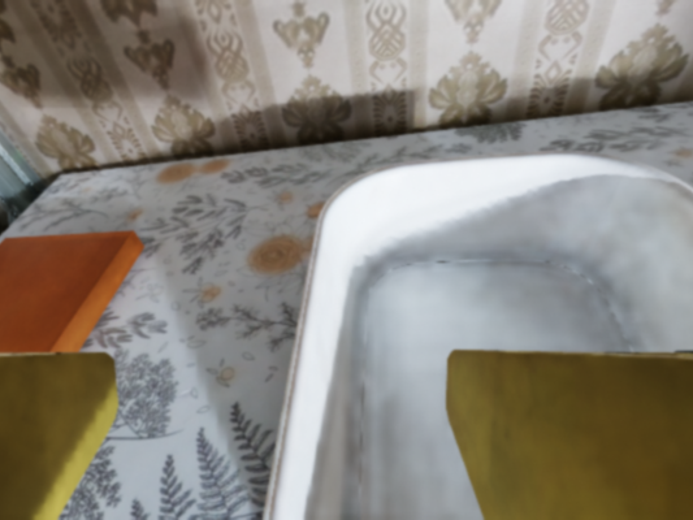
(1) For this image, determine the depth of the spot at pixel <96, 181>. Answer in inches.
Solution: 15.2 inches
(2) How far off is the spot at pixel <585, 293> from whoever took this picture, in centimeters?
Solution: 21.4 centimeters
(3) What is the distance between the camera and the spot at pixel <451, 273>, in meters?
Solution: 0.235 meters
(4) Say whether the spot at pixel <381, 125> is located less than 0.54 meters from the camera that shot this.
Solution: yes
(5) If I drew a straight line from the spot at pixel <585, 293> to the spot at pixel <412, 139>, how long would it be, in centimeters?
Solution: 20.5 centimeters
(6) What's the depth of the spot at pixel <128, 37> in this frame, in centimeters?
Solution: 32.9 centimeters
